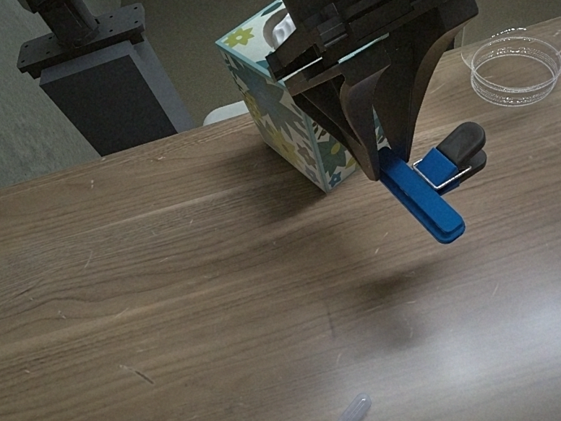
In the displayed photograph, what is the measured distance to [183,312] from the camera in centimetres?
39.4

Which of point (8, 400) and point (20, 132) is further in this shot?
point (20, 132)

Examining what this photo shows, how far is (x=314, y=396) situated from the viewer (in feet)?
1.07

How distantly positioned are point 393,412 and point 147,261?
0.26 meters

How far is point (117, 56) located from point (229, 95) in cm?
127.1

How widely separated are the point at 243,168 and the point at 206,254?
104mm

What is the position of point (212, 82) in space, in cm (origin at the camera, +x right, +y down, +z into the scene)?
(-29.6, -56.1, 197.9)

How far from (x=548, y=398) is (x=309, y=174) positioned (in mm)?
259

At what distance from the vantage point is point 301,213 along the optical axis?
421 millimetres

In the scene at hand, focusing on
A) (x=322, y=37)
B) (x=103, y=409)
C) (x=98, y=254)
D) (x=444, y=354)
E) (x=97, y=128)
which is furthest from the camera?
(x=97, y=128)

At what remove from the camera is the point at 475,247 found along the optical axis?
14.15 inches

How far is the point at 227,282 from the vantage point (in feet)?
1.31

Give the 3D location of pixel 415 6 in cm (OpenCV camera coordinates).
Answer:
(5.7, -8.6, 18.8)

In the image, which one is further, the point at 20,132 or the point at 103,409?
the point at 20,132

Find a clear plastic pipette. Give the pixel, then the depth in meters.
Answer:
(355,414), 0.303 meters

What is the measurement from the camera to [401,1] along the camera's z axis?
0.19 metres

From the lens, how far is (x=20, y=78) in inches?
55.83

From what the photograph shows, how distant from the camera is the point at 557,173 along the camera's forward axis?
14.89 inches
